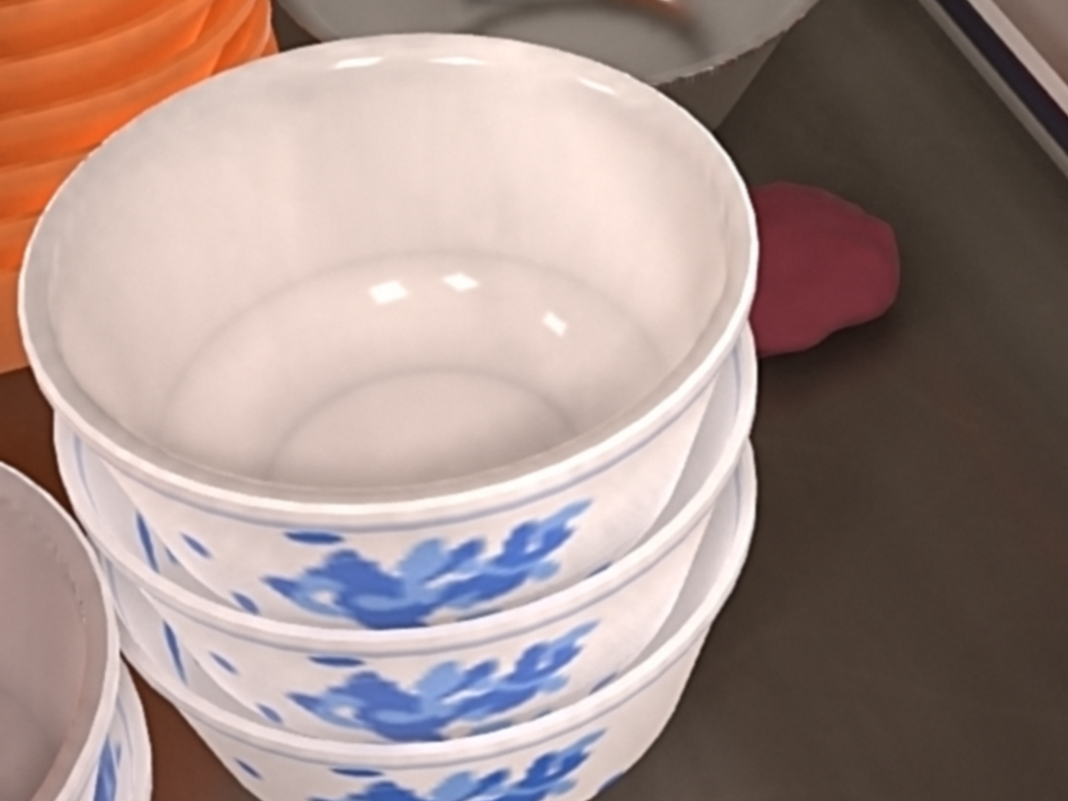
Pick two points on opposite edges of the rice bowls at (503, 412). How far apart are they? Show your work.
True size ≈ 10.9 cm
Edge pixels: (86, 531), (753, 341)
Size in pixels = √((753 - 86)² + (531 - 341)²) = 694 px
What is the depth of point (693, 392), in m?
0.33
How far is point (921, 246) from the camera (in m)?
0.54
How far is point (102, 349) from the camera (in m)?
0.36
